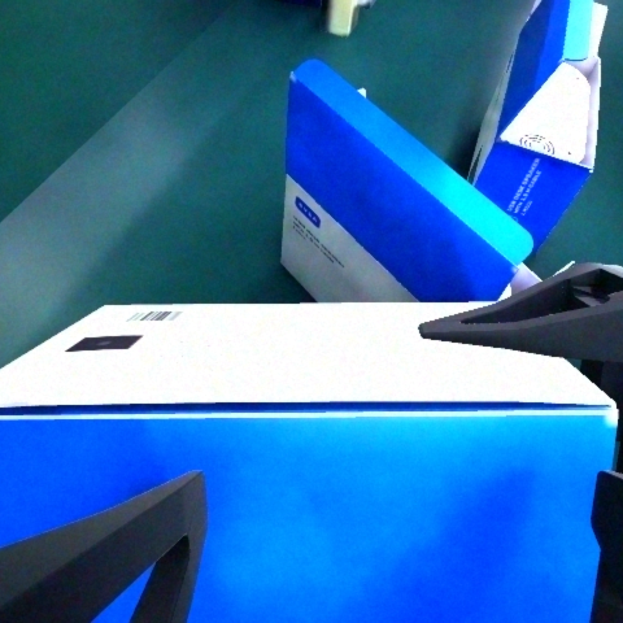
sideways and vertical correction to aim the gripper at the surface at (460, 242)? The offset is 5.0 cm to the right and 3.0 cm up.
sideways and vertical correction to aim the gripper at the surface at (362, 143)? The offset is 0.1 cm to the left and 8.0 cm up.
Give the horizontal offset in the image from the fingertips to the surface at (513, 448). Just about 3.3 cm to the right.
Along the gripper's pointing direction, would the surface at (460, 242) lie beyond a 30 cm advance? (yes/no) No
